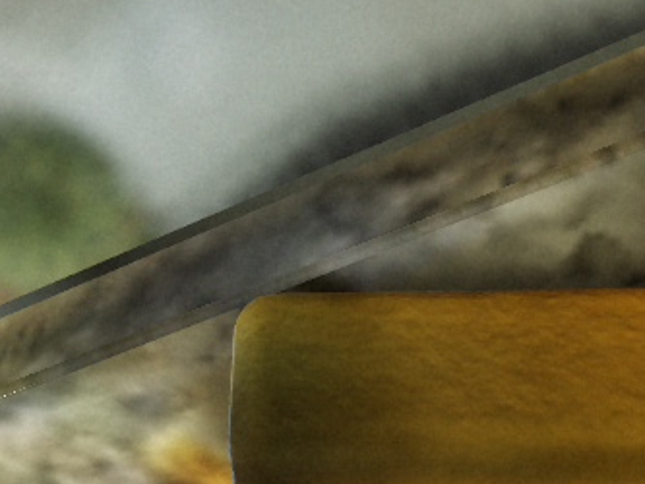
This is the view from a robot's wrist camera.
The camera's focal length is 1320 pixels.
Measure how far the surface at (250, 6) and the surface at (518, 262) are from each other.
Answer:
3.1 inches
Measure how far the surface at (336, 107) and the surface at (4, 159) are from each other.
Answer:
3.1 inches
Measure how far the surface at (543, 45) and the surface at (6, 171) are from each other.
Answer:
4.3 inches
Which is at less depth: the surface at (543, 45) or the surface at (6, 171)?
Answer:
The surface at (543, 45)
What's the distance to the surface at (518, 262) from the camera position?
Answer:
7.3 inches
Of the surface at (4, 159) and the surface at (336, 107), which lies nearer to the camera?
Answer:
The surface at (336, 107)
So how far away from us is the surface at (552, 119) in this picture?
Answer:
7.1 inches
